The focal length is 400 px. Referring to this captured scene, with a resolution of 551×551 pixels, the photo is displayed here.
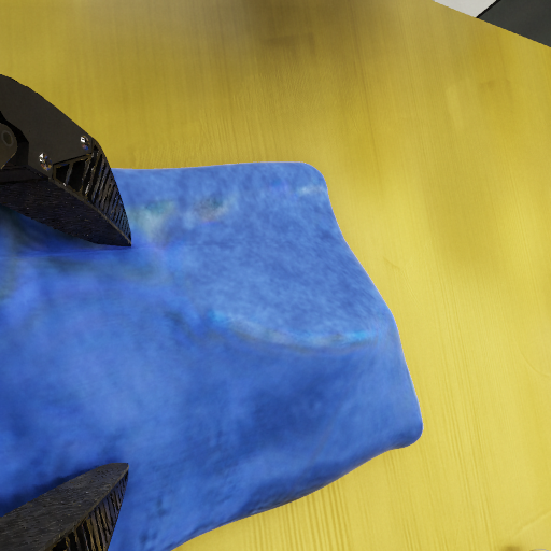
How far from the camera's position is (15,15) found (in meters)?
0.21

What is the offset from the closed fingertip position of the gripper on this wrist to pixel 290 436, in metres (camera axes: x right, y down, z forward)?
(0.075, 0.050, 0.018)

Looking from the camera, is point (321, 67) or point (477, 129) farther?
point (477, 129)

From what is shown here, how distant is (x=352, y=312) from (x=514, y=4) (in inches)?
61.11

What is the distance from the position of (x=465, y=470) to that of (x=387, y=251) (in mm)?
181

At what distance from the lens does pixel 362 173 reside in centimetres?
30.8

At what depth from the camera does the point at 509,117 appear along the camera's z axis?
0.42 metres

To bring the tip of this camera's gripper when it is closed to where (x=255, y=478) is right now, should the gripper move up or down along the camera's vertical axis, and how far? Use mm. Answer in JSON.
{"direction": "down", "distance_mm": 70}

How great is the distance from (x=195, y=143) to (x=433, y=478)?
288 mm

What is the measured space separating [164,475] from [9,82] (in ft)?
0.54

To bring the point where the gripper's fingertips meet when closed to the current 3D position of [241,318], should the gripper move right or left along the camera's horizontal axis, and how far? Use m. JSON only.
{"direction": "right", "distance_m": 0.051}

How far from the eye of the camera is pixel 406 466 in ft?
0.92

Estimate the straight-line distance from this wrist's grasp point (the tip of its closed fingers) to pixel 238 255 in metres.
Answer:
0.07

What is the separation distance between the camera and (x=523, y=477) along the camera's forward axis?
0.34 m

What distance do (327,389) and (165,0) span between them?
0.849 feet

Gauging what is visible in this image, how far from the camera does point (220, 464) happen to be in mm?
199

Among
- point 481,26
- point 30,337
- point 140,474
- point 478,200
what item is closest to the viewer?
point 30,337

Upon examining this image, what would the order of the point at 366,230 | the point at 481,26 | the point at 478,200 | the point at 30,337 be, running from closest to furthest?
1. the point at 30,337
2. the point at 366,230
3. the point at 478,200
4. the point at 481,26

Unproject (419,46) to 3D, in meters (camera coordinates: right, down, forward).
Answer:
(0.134, -0.213, 0.369)

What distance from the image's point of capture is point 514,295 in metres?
0.38

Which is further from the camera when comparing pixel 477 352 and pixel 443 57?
pixel 443 57

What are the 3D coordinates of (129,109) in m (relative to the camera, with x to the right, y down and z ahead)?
(-0.084, -0.096, 0.229)

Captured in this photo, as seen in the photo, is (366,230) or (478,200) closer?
(366,230)

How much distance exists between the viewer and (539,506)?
13.50 inches

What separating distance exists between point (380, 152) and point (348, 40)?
0.10 metres

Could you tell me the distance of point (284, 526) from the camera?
23.2cm

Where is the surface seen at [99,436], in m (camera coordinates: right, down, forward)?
(-0.075, 0.068, 0.168)
